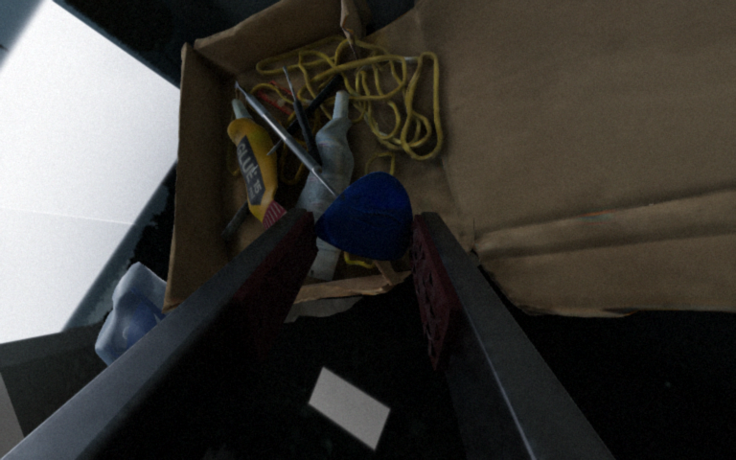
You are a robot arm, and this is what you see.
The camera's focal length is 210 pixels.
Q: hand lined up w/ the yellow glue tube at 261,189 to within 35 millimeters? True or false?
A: False.
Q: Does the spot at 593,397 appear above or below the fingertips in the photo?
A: Below.
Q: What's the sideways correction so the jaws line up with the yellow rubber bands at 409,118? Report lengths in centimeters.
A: 2.1 to the right
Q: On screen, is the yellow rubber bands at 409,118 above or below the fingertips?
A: Above.
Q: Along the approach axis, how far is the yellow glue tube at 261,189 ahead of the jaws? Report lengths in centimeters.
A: 5.0
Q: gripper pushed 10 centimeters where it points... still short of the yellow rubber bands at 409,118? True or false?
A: False.
